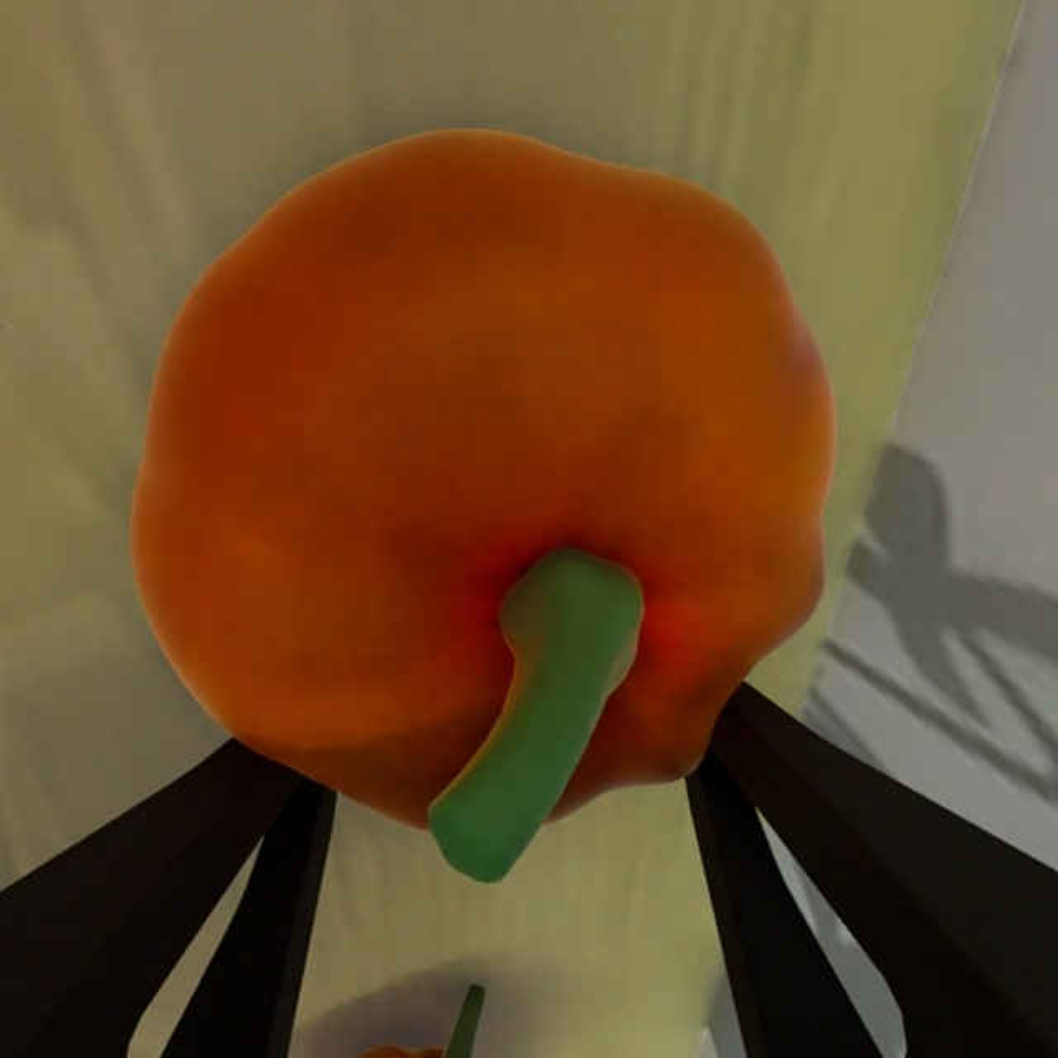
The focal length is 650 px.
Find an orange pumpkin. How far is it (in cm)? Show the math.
Pixel: (526, 496)
Endpoints: (309, 777), (666, 175)
Span in pixels = sqrt((666 - 309)^2 + (777 - 175)^2) = 700 px
True span ≈ 6.6 cm
Depth = focal length * true span / span in pixels = 650 * 6.6 / 700 = 6.1 cm
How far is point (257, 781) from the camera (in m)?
0.07
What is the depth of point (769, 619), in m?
0.07
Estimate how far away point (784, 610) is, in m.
0.07
